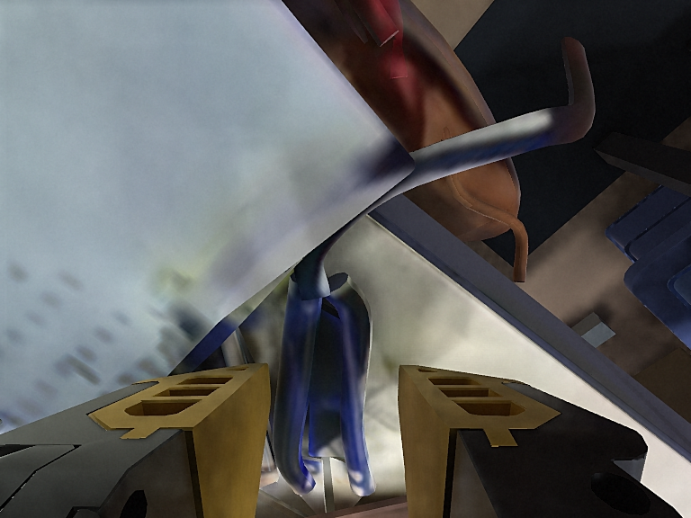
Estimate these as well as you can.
Guess how far the surface at (200,177) is from the lens. (Unit: cm)
Answer:
Close to 8 centimeters.
I want to know how far the surface at (669,358) is from the camera. (Unit: cm)
Answer:
Depth: 94 centimeters.
Guess how far the blue thread snips near (318,370) is from the lens. (Unit: cm)
Answer:
12 centimeters from the camera.
How far is the surface at (68,49) from me, looking through this camera, in cm?
Answer:
Its depth is about 7 centimeters.
What is the distance between the surface at (68,49) and the surface at (200,177), measured point to point, in cm?
Answer:
My estimate is 3 centimeters.
